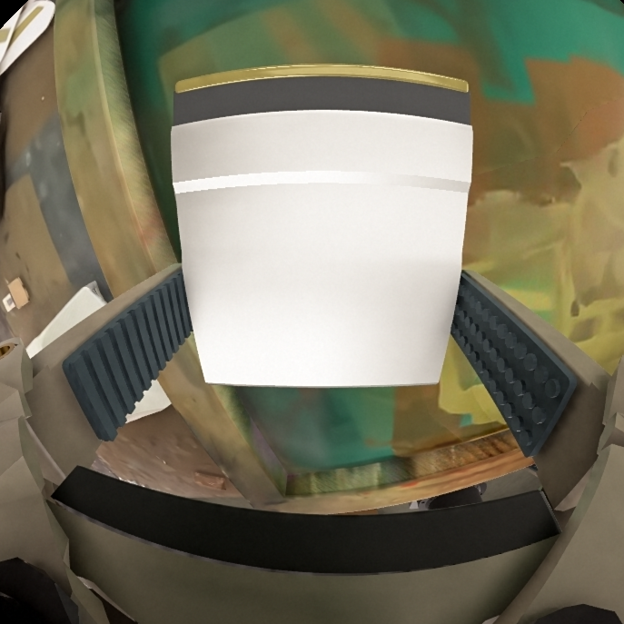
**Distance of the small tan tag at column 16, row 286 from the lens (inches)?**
About 6.4 inches.

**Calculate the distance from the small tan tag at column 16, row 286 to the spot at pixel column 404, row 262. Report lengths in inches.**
About 11.1 inches.

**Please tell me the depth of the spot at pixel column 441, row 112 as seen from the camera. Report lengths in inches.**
About 2.4 inches.

